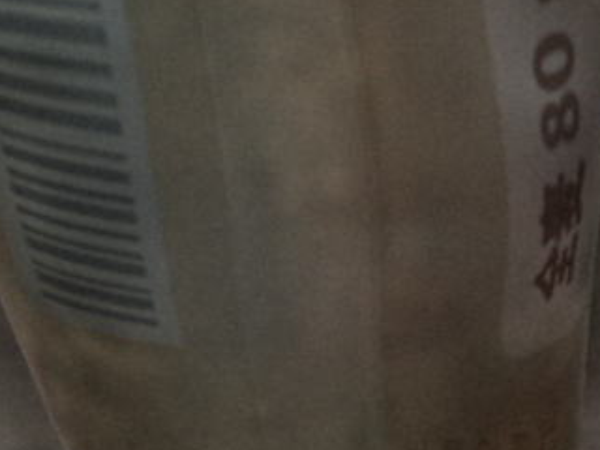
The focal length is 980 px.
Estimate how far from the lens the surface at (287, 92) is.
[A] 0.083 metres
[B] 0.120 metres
A
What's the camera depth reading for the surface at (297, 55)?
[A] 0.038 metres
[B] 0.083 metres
B
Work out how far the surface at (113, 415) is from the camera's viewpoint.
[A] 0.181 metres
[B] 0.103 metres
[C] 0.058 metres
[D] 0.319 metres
B
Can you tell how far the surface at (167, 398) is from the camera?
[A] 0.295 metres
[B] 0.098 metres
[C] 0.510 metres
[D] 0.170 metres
B
